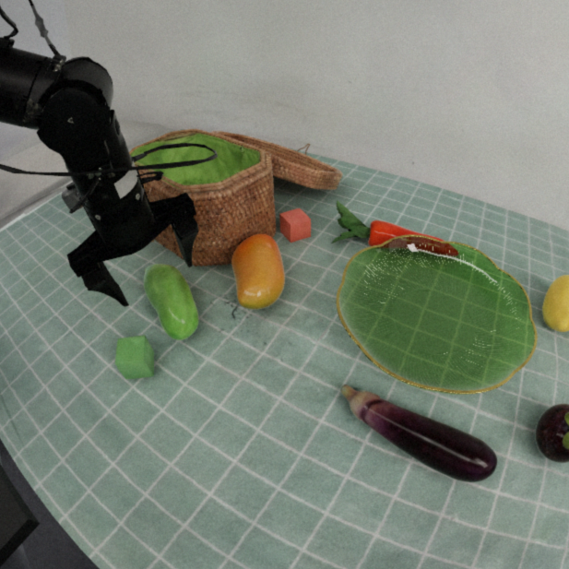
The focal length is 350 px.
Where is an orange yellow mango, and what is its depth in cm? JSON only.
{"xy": [250, 270], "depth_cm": 40.6}
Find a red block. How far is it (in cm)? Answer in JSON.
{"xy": [298, 230], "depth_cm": 51.9}
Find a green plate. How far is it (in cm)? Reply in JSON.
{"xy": [409, 297], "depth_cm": 43.4}
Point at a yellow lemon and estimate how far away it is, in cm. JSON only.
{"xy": [557, 307], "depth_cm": 35.9}
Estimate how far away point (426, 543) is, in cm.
21.3
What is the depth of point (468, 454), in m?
0.237
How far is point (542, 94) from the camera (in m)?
0.471
